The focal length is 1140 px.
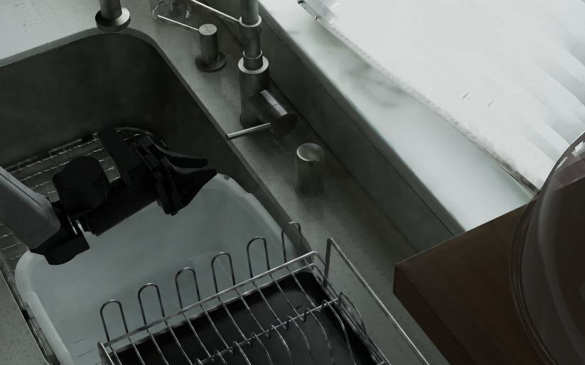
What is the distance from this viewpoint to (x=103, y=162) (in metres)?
2.097

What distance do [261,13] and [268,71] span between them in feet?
0.442

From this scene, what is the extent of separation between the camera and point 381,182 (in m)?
1.649

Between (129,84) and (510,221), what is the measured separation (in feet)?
4.039

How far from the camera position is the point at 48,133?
2.071 metres

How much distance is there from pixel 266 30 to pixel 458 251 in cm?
95.7

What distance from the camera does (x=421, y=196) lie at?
1.552 metres

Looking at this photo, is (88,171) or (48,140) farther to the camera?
(48,140)

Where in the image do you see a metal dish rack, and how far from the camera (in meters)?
[105, 360], 1.351 meters

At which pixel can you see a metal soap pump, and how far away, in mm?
(206, 34), 1853 mm

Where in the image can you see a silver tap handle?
(275, 121)

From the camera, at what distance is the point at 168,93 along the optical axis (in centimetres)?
198.2

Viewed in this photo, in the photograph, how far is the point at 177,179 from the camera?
5.469 feet

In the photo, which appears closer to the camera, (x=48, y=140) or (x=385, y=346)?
(x=385, y=346)

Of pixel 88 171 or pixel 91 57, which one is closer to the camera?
pixel 88 171

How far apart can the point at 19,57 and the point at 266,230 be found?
0.567m

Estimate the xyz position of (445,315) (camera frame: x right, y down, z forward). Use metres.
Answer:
(0.119, 0.103, 0.889)

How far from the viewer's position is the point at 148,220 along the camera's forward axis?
1.778 meters

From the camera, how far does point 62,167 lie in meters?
2.089

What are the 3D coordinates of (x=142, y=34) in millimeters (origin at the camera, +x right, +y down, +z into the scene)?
(-260, -257, 1975)
